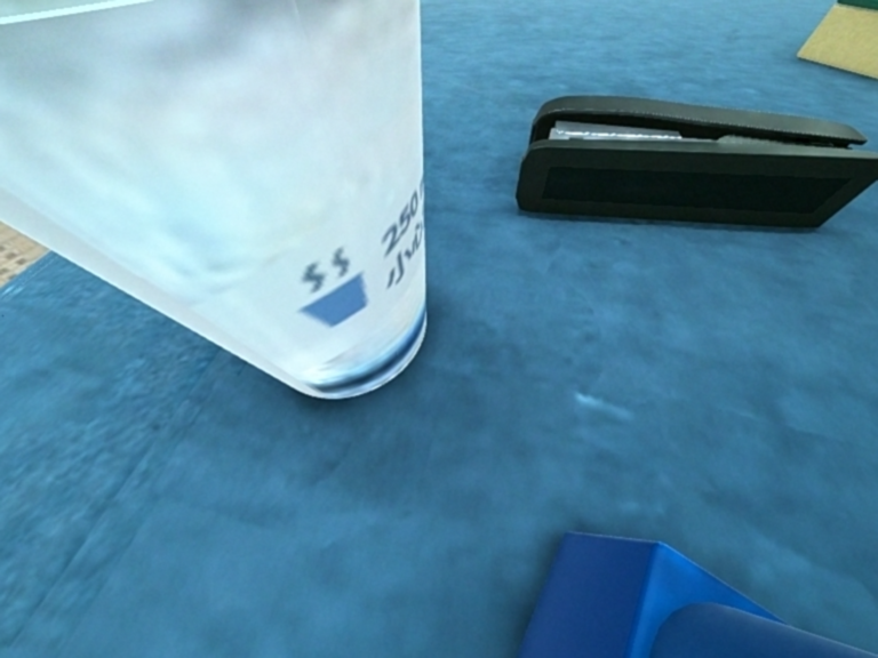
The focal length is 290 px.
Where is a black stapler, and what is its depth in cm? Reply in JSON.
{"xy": [699, 177], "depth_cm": 10.7}
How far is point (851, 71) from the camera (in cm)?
19.2
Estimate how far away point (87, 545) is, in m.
0.072
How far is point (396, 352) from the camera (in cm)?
8.0
